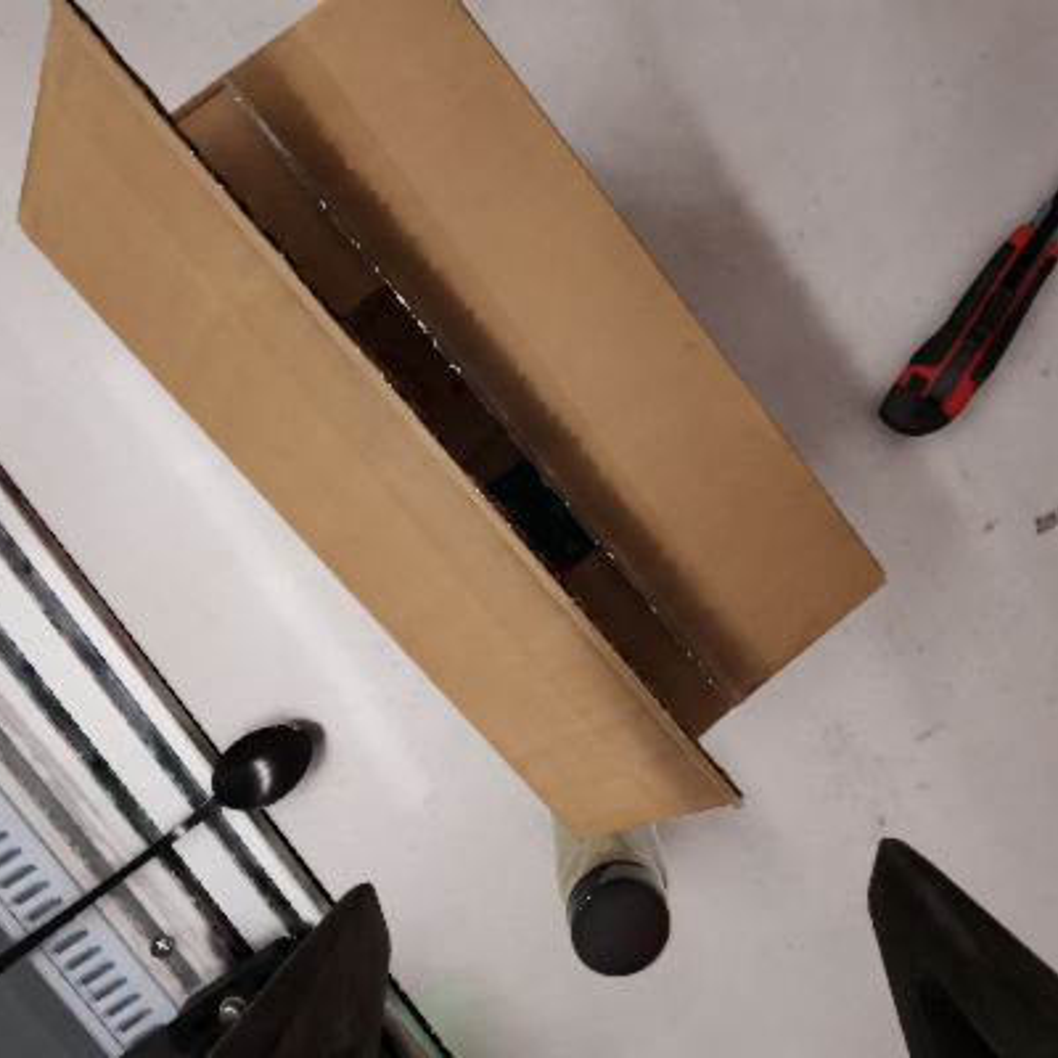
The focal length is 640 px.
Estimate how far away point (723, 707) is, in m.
0.204
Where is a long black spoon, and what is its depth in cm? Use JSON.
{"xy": [252, 768], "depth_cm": 33.8}
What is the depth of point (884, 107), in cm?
36.1
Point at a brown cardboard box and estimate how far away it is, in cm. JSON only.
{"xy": [191, 202], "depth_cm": 14.1}
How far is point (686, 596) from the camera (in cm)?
19.9
